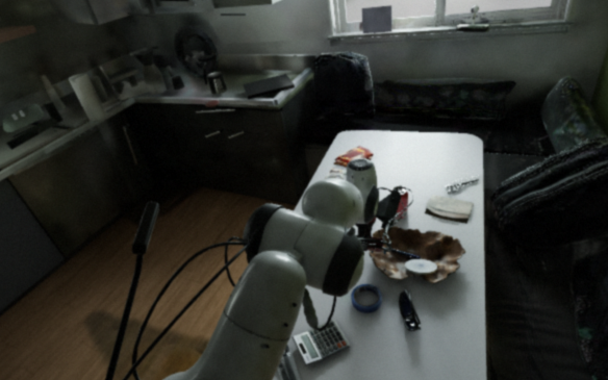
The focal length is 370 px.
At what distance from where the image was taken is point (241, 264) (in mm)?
2451

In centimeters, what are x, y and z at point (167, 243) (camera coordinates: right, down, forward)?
(-100.2, 38.7, 274.0)

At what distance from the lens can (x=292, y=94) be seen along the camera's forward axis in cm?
239.4

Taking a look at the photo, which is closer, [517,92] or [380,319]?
[380,319]

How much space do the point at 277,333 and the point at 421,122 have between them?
2.308 m

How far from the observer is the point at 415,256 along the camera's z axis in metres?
1.300

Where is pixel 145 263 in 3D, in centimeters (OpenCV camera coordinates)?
(-109.9, 51.0, 259.3)

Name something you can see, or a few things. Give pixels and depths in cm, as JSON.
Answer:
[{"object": "brown wavy-edged dish", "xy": [444, 245], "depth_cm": 129.7}, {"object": "grey calculator", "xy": [322, 349], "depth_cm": 107.9}, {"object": "blue tape roll", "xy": [378, 303], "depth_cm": 116.5}, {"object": "black sunglasses", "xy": [406, 299], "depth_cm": 116.9}]

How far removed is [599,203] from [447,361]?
0.829 metres

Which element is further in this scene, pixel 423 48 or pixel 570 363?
pixel 423 48

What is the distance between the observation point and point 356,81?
241.8 centimetres

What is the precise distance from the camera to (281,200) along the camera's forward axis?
9.133 ft

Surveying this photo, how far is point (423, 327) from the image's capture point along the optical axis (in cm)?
110.6

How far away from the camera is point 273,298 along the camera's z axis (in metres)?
0.527

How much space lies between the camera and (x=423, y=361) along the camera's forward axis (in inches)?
40.32

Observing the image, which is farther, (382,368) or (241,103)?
(241,103)

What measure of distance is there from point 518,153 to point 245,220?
1860 mm

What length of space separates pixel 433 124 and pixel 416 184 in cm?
103.0
